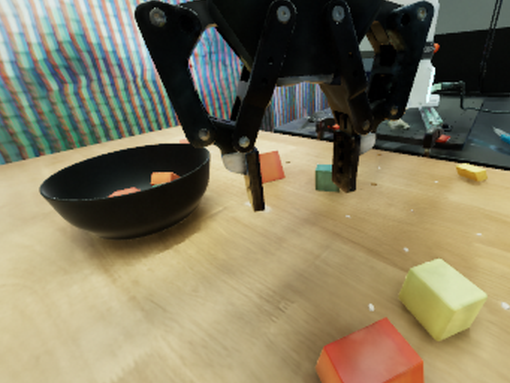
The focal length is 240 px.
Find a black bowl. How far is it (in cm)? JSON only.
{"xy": [84, 187], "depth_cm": 30.3}
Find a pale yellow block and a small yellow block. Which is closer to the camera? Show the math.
Pale yellow block: at (437, 287), depth ≈ 15.2 cm
Small yellow block: at (482, 175), depth ≈ 33.4 cm
Compare the depths: 15.2 < 33.4
Closer to the camera: pale yellow block
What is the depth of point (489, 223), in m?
0.25
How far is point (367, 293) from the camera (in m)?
0.18
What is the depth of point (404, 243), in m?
0.23
